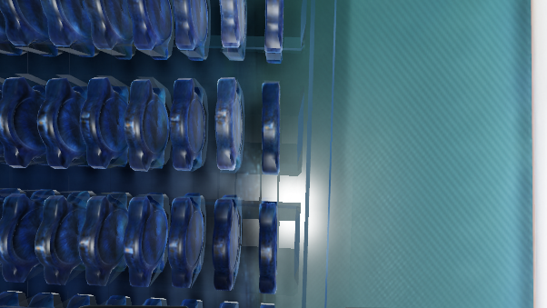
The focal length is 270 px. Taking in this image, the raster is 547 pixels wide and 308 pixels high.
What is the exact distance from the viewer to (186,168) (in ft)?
0.425

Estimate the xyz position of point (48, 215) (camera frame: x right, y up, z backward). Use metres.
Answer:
(-0.109, -0.030, -0.129)

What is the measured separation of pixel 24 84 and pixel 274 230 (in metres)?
0.142

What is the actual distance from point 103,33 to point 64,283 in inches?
4.94

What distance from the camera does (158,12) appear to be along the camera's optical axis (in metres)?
0.137

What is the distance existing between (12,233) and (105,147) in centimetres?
5.9

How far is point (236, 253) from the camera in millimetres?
147

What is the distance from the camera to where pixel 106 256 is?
5.26 inches

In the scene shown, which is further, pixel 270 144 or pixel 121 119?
pixel 121 119

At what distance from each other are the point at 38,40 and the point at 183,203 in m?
0.115

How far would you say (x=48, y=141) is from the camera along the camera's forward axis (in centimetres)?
12.7

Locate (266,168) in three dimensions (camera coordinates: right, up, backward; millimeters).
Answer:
(-4, -7, -127)

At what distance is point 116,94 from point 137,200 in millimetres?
57

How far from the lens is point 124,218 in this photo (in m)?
0.149

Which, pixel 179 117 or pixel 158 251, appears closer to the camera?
pixel 179 117

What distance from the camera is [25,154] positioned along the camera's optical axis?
0.134 metres

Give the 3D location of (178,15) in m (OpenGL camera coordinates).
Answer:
(-0.044, 0.064, -0.125)

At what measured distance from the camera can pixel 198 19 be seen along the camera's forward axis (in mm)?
137

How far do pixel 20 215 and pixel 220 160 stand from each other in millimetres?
103

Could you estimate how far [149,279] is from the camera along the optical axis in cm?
13.3
